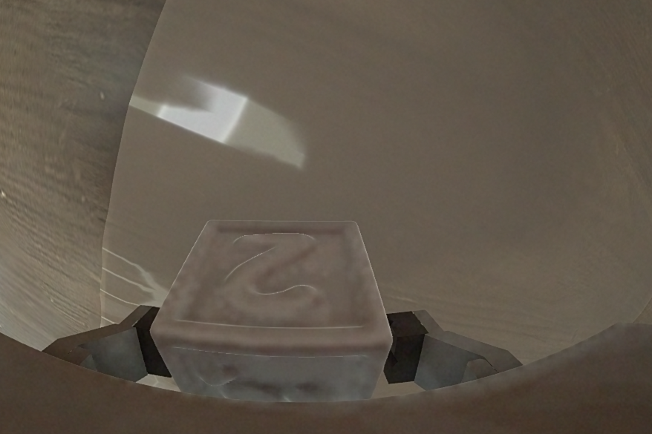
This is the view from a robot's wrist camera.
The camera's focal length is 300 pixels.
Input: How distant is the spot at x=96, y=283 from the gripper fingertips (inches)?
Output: Approx. 4in
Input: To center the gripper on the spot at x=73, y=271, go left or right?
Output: Left
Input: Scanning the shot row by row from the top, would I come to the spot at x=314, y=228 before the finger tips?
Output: Yes
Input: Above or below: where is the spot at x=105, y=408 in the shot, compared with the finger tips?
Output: Below
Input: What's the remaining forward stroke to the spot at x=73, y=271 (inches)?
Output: Approx. 1in
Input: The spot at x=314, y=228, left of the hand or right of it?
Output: Right
